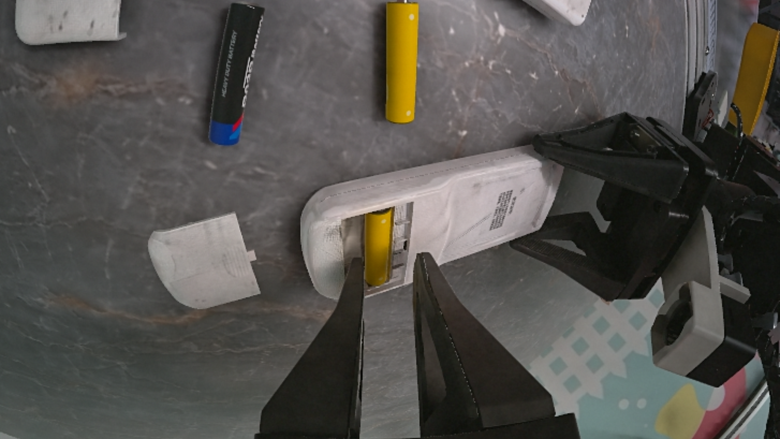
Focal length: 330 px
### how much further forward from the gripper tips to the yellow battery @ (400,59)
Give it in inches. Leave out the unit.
0.8

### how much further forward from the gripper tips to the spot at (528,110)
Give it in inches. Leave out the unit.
2.3

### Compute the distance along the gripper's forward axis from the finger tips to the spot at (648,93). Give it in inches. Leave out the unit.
4.8

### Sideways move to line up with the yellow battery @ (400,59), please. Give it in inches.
right: 0.1

